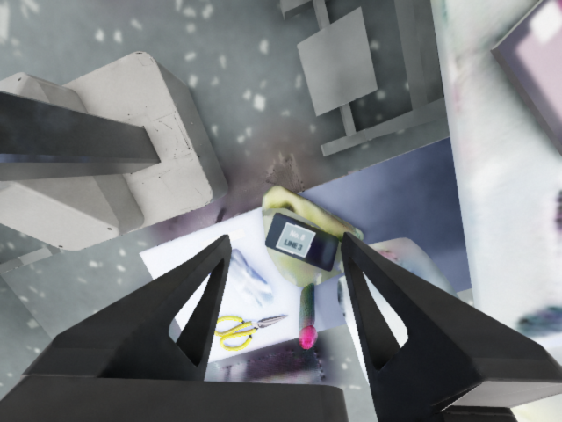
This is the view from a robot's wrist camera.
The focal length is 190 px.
the yellow scissors seen at <226, 333>-the black phone seen at <285, 232> closer to camera	The black phone.
farther target (the point at <235, 327>, the point at <140, 167>)	The point at <140, 167>.
the point at <405, 142> observed depth	822 millimeters.
